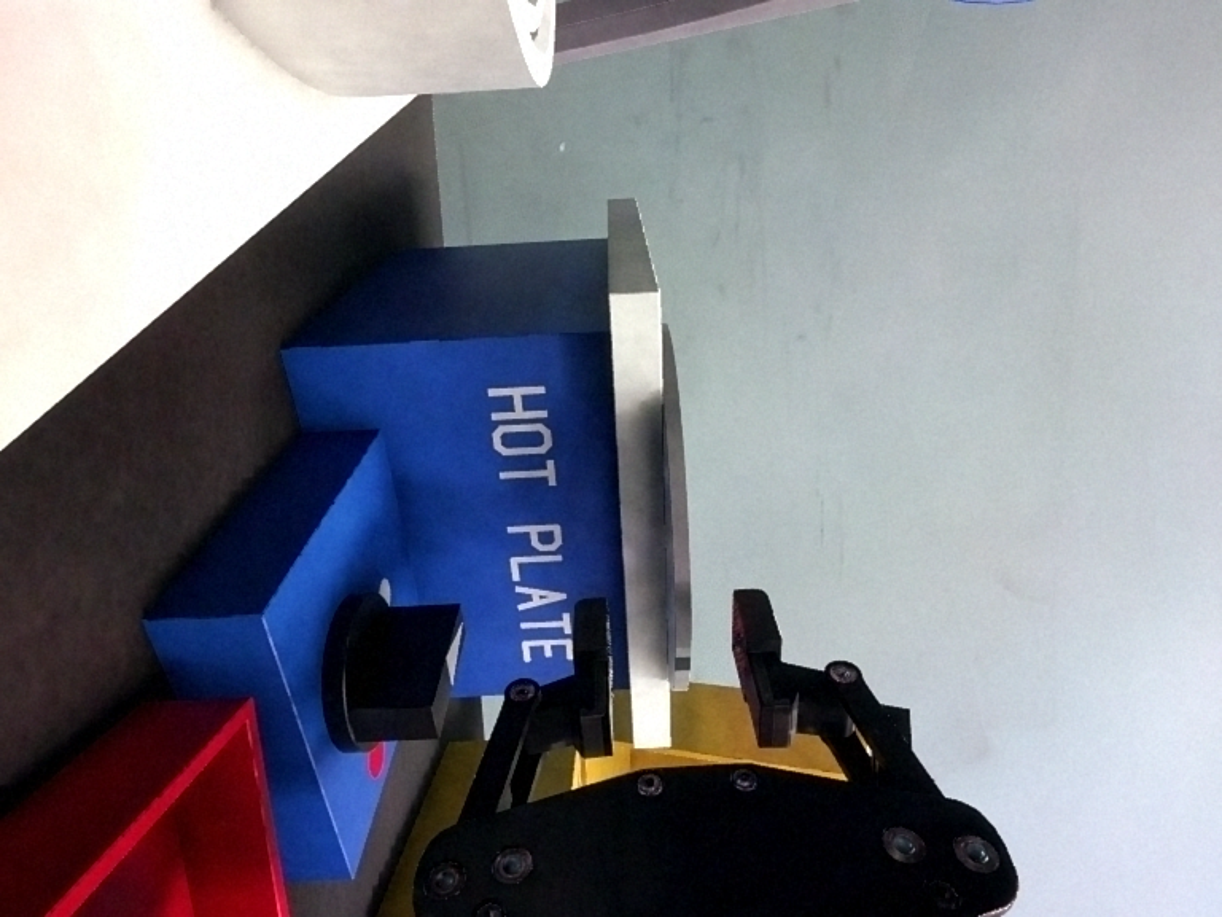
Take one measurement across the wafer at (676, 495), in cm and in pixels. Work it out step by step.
True size ≈ 8.9 cm
Endpoints: (673, 350), (681, 690)
Apparent size = √((681 - 673)² + (690 - 350)²) = 340 px
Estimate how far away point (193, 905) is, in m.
0.135
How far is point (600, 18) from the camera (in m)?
0.317
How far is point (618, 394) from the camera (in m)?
0.181
